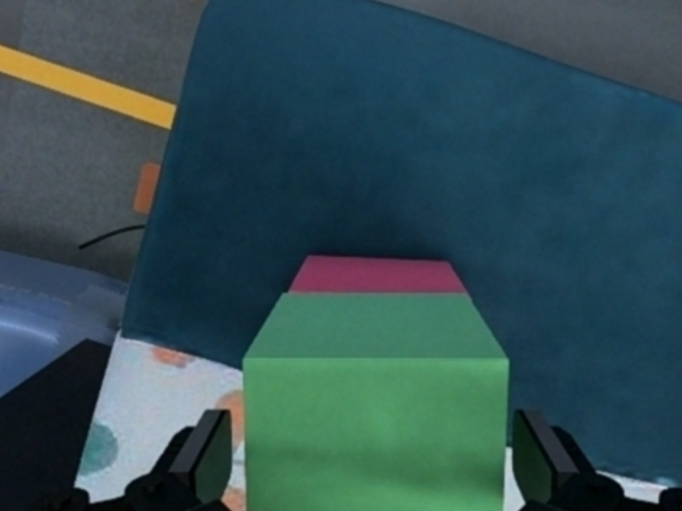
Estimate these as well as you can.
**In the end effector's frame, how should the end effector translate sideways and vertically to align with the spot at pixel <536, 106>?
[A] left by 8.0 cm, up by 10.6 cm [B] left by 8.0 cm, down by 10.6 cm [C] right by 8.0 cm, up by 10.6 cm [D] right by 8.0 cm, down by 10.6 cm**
[C]

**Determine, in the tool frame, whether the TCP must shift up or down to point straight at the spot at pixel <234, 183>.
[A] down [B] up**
[B]

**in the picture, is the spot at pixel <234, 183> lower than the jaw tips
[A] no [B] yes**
[A]

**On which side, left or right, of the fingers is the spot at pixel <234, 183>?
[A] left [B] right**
[A]

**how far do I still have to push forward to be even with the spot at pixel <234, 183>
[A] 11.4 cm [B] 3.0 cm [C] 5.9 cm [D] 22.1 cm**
[A]

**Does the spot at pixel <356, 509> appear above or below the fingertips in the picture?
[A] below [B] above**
[A]

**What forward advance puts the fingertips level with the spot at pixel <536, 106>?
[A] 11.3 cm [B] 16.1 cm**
[A]

